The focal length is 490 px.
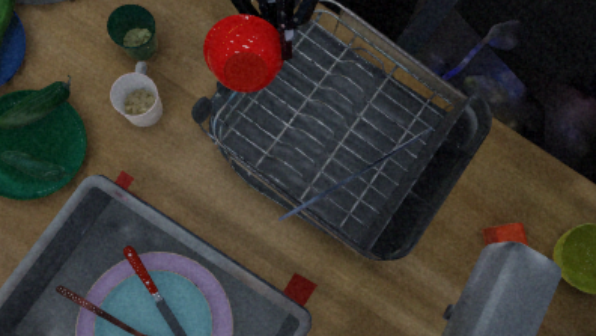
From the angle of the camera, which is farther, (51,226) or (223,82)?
(51,226)

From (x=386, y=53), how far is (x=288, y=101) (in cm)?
18.8

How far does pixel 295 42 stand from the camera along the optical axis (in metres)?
0.89

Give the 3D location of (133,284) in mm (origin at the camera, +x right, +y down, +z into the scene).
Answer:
(-270, 190, 811)

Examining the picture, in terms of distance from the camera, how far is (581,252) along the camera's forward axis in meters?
0.92

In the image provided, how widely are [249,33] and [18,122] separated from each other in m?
0.45

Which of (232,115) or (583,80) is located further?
(583,80)

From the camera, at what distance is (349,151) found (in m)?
0.84

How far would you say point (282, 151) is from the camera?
855 millimetres

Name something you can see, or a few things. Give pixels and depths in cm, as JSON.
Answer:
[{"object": "gray plastic bin", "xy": [85, 249], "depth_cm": 81.7}, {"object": "dark green cup", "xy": [127, 21], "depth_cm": 84.4}, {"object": "dark green plate", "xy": [57, 143], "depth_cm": 83.8}, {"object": "red bowl", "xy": [234, 39], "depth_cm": 61.5}, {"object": "white mug", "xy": [122, 82], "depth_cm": 80.1}]

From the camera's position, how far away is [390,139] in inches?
33.70

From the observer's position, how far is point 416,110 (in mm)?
888

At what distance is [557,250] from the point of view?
0.87m

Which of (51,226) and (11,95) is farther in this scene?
(11,95)

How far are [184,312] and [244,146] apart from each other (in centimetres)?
29.3

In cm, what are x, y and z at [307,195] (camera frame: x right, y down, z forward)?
(1.7, 4.6, 84.5)

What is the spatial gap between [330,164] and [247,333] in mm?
317

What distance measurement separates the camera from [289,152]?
2.808 ft
